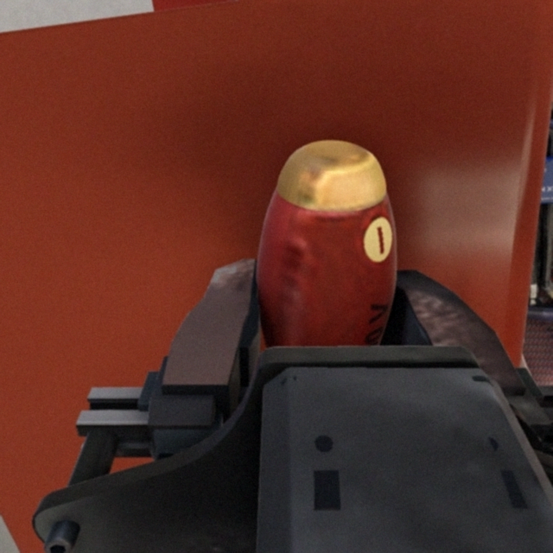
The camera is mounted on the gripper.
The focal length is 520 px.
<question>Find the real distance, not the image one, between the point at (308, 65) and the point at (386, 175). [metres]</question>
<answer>Measured in 3D, the distance from the point at (308, 65) to the point at (386, 175) is 0.037 m.</answer>
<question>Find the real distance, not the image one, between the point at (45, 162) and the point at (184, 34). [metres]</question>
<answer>Measured in 3D, the distance from the point at (45, 162) to the point at (184, 34) is 0.068 m.</answer>
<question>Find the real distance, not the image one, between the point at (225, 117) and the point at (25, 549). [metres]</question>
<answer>Measured in 3D, the distance from the point at (225, 117) to the point at (25, 549) is 0.291 m.</answer>
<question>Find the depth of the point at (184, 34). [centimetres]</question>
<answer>From where the picture was taken, the point at (184, 34) is about 14.5 cm away.</answer>
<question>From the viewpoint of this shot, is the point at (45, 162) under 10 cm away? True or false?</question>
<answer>False</answer>
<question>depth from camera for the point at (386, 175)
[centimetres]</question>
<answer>From the lens, the point at (386, 175) is about 14.9 cm away.</answer>
